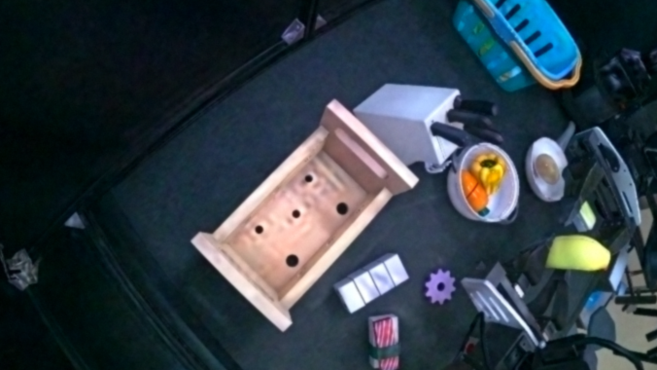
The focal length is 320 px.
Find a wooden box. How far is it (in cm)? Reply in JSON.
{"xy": [330, 157], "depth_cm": 43.6}
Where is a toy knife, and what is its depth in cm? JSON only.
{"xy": [449, 131], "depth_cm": 30.2}
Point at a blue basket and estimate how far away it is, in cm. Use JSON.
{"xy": [537, 8], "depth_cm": 43.0}
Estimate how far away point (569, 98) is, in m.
0.491
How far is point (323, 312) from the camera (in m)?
0.414
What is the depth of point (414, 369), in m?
0.412
